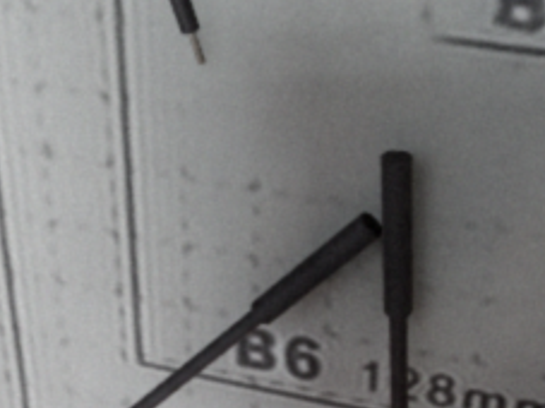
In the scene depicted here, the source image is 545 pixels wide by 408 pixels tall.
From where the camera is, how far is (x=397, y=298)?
0.11 meters

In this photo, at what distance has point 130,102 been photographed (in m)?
0.12

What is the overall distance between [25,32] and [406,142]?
0.165 feet

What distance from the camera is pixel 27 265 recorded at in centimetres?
13.3

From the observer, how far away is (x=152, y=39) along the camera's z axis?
0.362 feet

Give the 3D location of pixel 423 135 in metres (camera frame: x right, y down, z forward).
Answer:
(0.018, -0.008, 0.104)

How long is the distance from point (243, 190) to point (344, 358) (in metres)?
0.03

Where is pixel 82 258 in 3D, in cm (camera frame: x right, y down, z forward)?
(-2.6, 0.8, 12.9)

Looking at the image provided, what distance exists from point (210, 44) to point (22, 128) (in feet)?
0.10

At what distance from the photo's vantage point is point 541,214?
104 millimetres

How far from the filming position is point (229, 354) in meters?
0.13

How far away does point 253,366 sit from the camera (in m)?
0.13

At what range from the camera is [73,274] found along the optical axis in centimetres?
13.1

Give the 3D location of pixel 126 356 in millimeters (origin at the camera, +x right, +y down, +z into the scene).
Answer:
(-21, 22, 135)

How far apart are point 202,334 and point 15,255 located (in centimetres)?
3.0

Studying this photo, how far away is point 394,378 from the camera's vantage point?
0.12m
